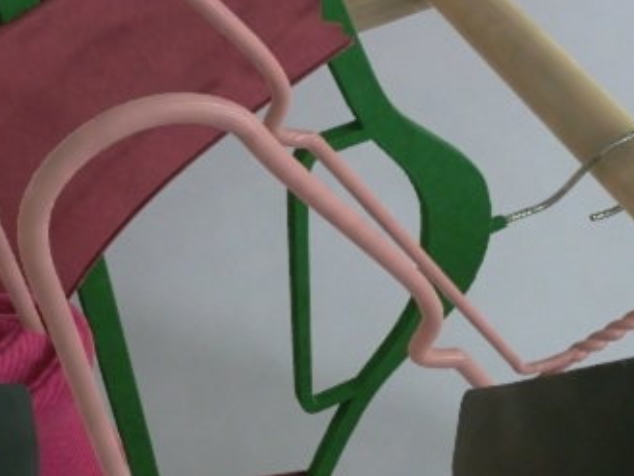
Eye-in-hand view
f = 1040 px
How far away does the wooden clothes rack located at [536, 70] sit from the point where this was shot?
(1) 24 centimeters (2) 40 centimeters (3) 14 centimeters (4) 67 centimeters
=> 2
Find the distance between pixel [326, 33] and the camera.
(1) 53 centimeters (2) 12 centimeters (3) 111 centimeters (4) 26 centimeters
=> 4
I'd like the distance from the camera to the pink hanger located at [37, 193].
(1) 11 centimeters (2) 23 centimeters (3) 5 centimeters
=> 1
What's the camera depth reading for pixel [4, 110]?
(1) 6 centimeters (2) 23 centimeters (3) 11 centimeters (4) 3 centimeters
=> 2
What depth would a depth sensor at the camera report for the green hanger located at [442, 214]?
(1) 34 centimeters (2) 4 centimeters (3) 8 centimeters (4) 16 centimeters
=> 1
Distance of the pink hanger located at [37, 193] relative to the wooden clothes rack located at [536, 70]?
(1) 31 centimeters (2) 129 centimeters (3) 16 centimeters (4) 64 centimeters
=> 1
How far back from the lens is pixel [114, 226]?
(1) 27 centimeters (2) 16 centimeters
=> 1
